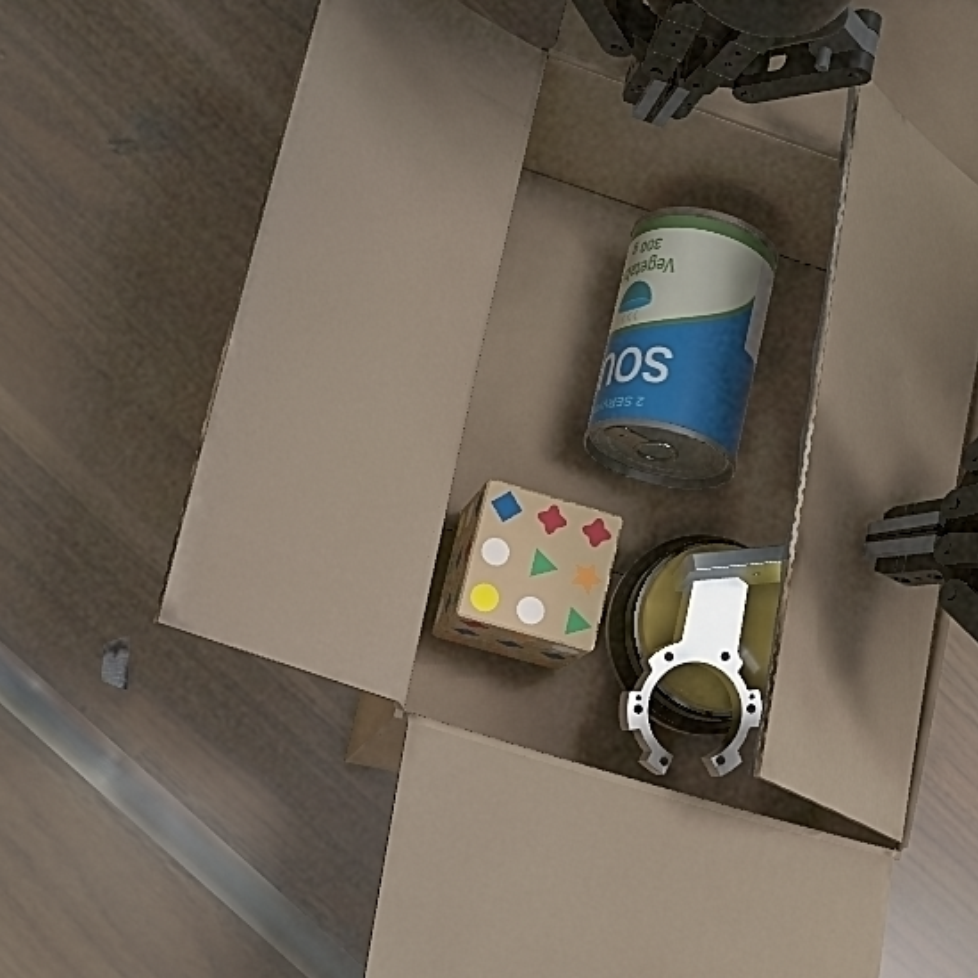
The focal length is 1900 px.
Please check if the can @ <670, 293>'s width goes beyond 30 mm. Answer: Yes.
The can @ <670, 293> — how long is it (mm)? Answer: Maybe 121 mm.
